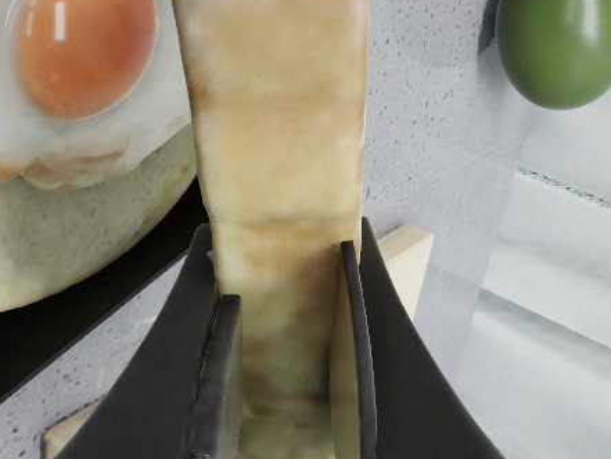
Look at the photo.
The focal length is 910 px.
**Question:** How far is point (577, 89) from where the picture was taken, in centimeters? Number only.
**Answer:** 43.2

**Question:** Can you estimate how far point (577, 89) is from point (251, 289), in centimeters? Number only.
**Answer:** 35.2

**Question:** If I'm looking through this camera, how far away is point (419, 236), in centimeters? Number only.
**Answer:** 45.1

**Question:** Please verify whether the lens is less than 8 cm from point (103, 43). Yes or no?
**Answer:** no

